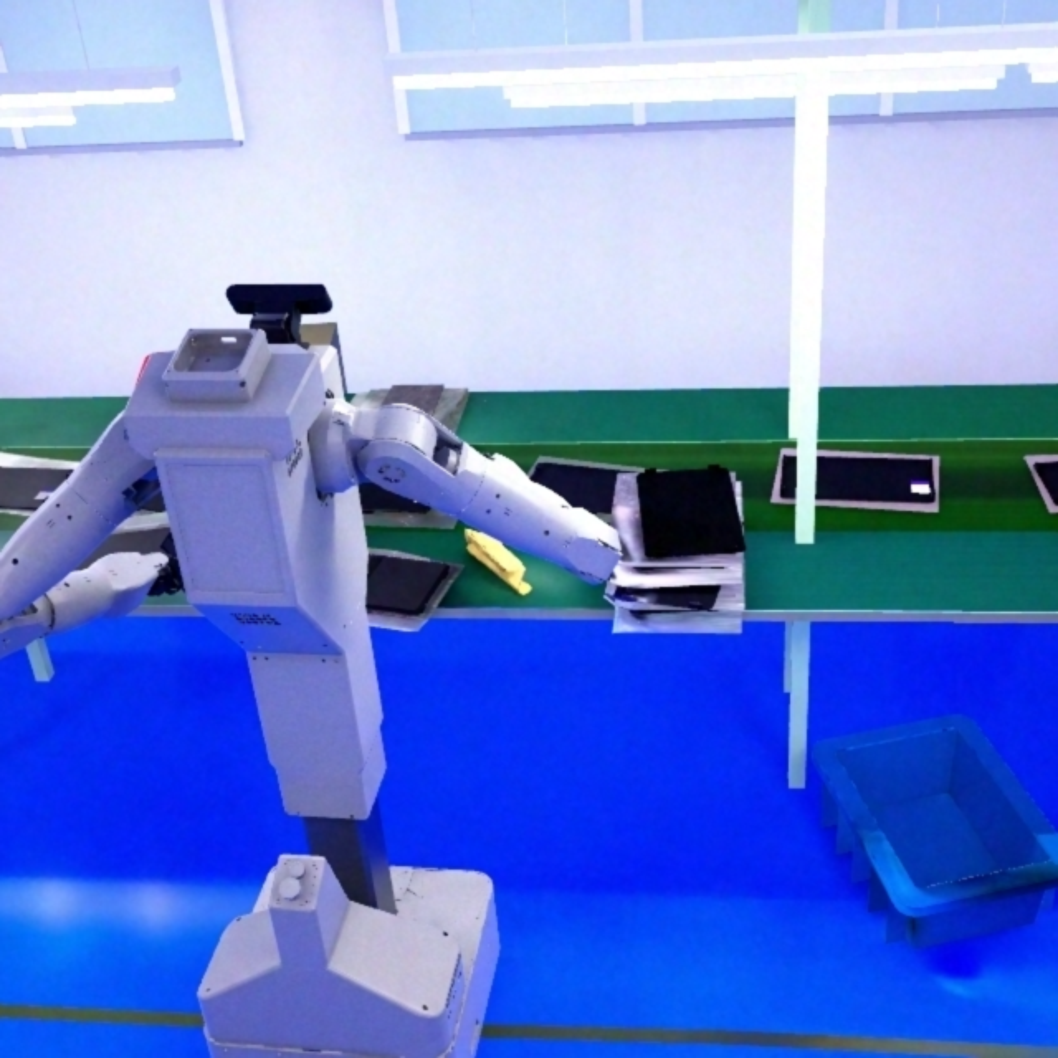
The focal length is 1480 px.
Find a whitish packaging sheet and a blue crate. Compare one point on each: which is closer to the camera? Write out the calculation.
Whitish packaging sheet: at (648, 625), depth ≈ 303.2 cm
Blue crate: at (948, 822), depth ≈ 353.6 cm
Depths: 303.2 < 353.6
Closer to the camera: whitish packaging sheet
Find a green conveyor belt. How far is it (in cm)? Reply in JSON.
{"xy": [1010, 498], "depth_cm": 335.5}
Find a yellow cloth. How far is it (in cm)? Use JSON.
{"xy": [483, 546], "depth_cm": 322.0}
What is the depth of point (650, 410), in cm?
385.0
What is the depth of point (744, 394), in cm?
389.0
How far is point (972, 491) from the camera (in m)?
3.391
